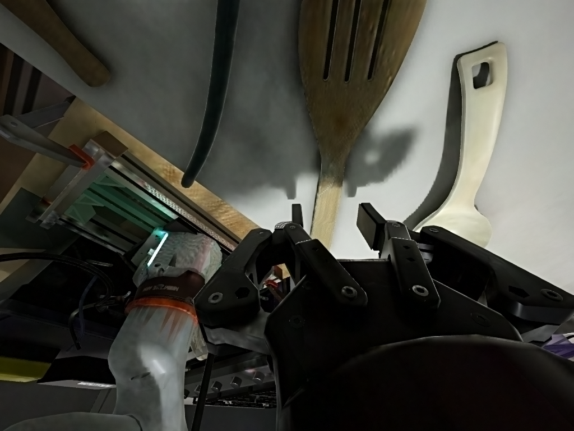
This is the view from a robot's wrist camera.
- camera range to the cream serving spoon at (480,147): 13.8 cm
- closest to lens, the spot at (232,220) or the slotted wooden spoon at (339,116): The slotted wooden spoon at (339,116)
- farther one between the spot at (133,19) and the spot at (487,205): The spot at (487,205)
